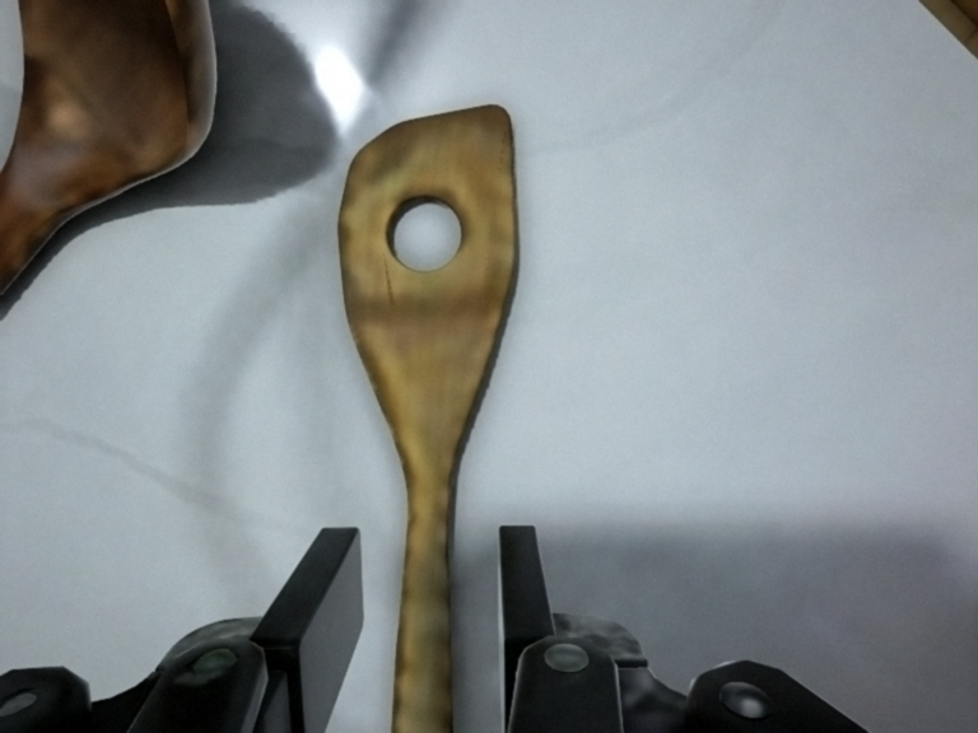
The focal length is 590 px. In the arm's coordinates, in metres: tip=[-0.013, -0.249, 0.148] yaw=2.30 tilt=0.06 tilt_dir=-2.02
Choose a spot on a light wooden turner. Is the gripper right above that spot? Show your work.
Light wooden turner: pixel (428, 331)
Where the gripper would land: (462, 450)
Gap right in the image ~ -0.010 m
Gap up in the image ~ 0.041 m
Image right, in the arm's axes = (cos(yaw), sin(yaw)) = (cos(2.30), sin(2.30)) = (-0.666, 0.746)
Image up, in the arm's axes = (-sin(yaw), cos(yaw)) = (-0.746, -0.666)
Move = gap right * image right + gap up * image up = -0.010 * (-0.666, 0.746) + 0.041 * (-0.746, -0.666) = (-0.024, -0.035) m
Goal = tip + move = (-0.013, -0.249) + (-0.024, -0.035) = (-0.037, -0.284) m
Length of the move = sqrt((-0.024)**2 + (-0.035)**2) = 0.042 m
Lined up (within 0.02 m)? 0.042 >= 0.02, so no
